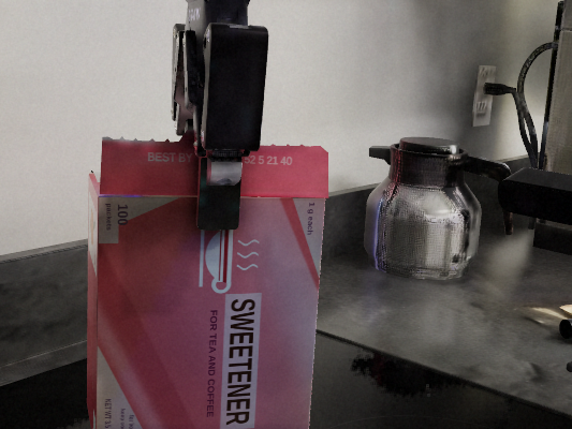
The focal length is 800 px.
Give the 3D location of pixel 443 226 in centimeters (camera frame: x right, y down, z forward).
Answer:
(20.3, 1.6, 103.3)

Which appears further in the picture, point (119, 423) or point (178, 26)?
point (178, 26)

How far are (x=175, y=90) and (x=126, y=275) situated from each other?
0.366 feet

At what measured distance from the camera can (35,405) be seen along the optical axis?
0.655 meters

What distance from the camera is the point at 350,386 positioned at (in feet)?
2.384

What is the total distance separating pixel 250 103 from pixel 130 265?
109mm

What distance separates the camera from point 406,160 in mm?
1054

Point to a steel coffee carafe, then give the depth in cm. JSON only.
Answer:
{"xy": [418, 194], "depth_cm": 104.4}

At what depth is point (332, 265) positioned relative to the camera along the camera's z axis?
110.0 cm

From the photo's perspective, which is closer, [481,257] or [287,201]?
[287,201]

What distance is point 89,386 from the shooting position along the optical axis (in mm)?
475

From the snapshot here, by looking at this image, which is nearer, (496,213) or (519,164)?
(496,213)

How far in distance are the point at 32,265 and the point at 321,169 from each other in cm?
40.7

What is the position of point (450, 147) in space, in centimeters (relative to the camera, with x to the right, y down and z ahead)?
(21.5, -8.8, 105.5)

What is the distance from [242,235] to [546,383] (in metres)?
0.443

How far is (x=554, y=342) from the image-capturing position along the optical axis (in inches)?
33.77

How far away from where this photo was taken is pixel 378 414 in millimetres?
676

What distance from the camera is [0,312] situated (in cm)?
72.7
